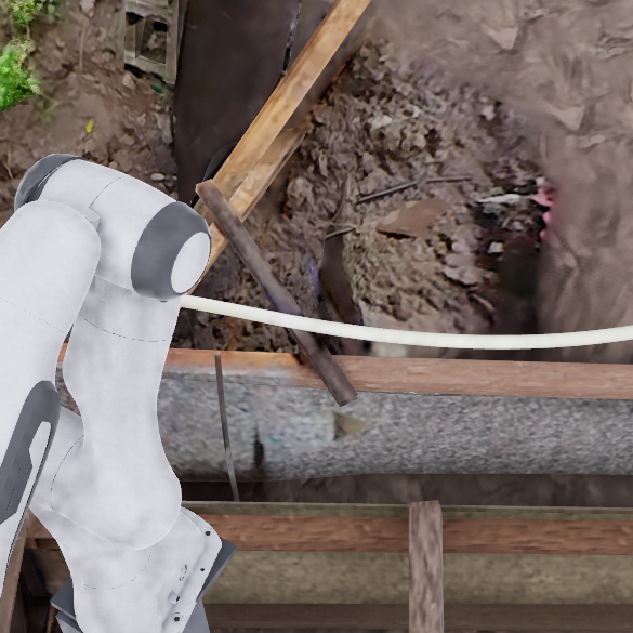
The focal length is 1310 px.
**From where this photo was taken, how far away is the dark board located at <239, 34> in m?**
2.38 metres

**From where this photo was taken, how far away is the wooden batten located at <211, 197> in m?**
2.32 metres

**From where this photo was taken, how far away is the white hose located at <552, 339> in m?**
2.03 metres

